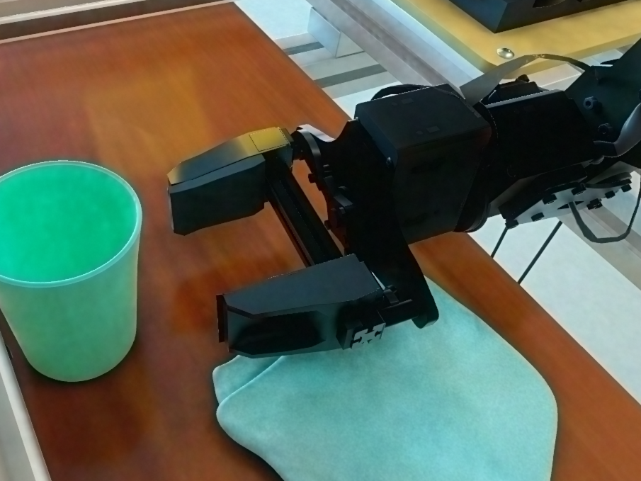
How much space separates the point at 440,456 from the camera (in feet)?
0.655

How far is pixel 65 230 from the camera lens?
200mm

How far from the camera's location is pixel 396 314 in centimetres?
18.8

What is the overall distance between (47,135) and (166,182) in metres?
0.067

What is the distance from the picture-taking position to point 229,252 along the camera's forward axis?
0.828ft

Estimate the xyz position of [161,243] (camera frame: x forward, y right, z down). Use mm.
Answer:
(249, -69, 1)

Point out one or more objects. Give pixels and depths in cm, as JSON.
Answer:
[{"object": "mint green cup", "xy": [40, 249], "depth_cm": 19.9}]

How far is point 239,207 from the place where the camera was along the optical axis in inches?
8.85

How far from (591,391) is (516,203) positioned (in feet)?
0.264

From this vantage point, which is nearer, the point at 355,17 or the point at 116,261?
the point at 116,261

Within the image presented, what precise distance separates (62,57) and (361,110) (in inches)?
8.51

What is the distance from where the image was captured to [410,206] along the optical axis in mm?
204

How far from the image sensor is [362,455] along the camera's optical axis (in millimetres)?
195

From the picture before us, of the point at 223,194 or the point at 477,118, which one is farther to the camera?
the point at 223,194

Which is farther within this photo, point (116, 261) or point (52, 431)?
point (52, 431)

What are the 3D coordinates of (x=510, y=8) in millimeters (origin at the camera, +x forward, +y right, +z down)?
(304, 97, -119)

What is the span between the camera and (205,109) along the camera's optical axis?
12.37 inches

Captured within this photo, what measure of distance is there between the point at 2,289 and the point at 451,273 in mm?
183
